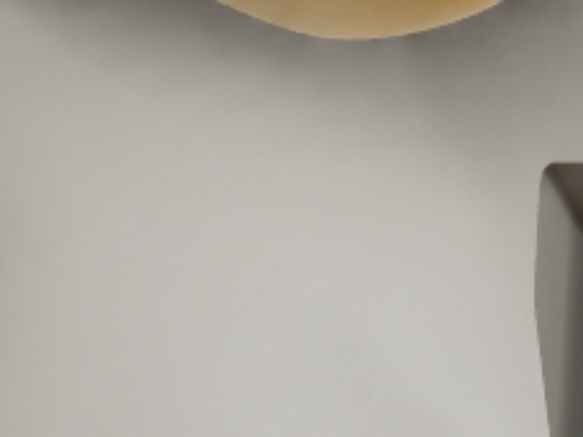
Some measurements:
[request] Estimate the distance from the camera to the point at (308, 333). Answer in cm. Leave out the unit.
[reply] 16
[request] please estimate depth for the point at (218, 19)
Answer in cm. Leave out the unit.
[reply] 15
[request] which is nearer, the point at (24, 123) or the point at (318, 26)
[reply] point at (318, 26)
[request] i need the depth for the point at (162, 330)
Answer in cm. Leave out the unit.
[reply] 16
